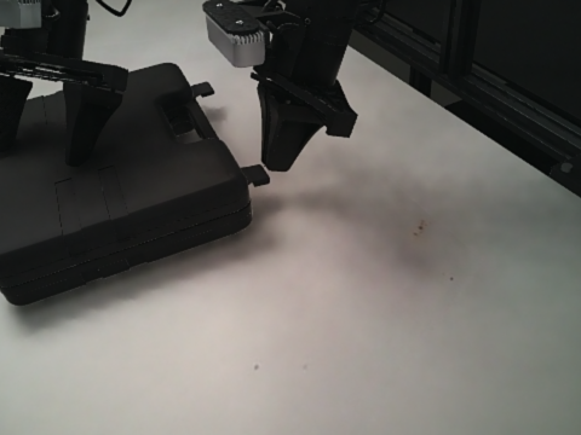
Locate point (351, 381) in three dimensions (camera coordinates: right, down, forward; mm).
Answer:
(41, 109, 375)

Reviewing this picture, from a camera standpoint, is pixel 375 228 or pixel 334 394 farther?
pixel 375 228

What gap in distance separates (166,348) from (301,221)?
164 millimetres

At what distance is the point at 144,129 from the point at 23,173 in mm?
114

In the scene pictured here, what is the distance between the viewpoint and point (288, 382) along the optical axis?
1.243ft

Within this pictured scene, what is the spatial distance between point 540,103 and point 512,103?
406 millimetres

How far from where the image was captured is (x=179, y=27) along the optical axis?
0.87 m

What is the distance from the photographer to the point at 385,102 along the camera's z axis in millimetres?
642

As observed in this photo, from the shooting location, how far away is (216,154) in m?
0.49

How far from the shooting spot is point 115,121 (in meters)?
0.55

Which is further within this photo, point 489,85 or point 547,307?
point 489,85

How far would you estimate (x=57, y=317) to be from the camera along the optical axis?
0.44 meters

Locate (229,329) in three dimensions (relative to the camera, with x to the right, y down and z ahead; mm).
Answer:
(-46, 83, 418)

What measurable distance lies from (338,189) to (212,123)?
19.3 cm

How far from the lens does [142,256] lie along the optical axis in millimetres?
464

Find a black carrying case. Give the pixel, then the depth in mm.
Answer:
[143,202], 450 mm

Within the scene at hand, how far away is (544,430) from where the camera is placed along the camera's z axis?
338mm

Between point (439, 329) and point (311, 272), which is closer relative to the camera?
point (439, 329)
